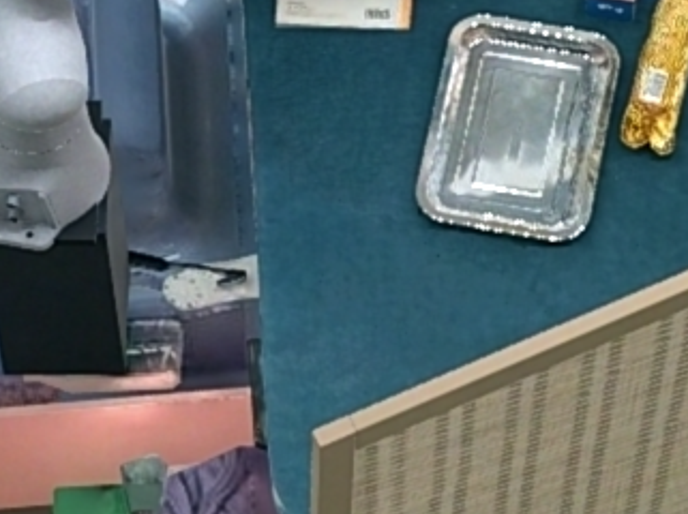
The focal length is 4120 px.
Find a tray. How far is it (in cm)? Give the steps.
Position in the image: (511, 112)
Edges: (433, 110), (603, 144)
Span in pixels = √((603 − 433)² + (144 − 110)²) = 173 px
Real span ≈ 18.7 cm
Distance from the camera = focal length × real span ÷ span in pixels = 4120 × 18.7 ÷ 173 = 445.3 cm
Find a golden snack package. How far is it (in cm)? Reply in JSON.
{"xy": [656, 61], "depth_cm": 440.4}
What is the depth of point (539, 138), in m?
4.420
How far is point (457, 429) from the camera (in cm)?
329.5
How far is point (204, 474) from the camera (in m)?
4.757
